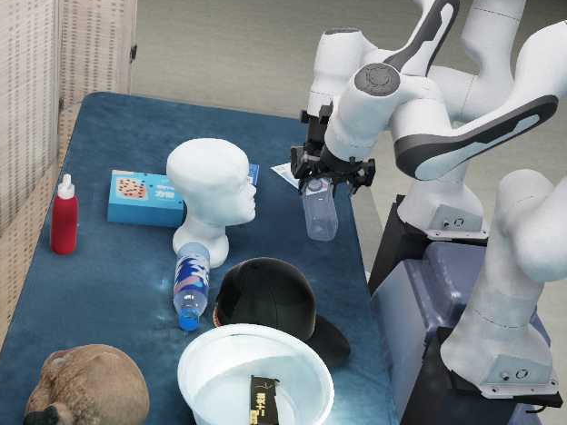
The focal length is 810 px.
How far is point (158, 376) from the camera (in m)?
1.425
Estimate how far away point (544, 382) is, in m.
1.525
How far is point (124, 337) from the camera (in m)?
1.497
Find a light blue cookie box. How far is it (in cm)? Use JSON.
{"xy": [129, 199], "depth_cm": 179.9}
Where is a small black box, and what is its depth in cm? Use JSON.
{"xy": [259, 387], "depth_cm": 140.7}
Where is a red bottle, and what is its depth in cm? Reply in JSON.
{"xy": [67, 212], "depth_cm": 162.0}
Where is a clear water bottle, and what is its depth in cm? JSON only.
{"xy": [324, 222], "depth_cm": 152.4}
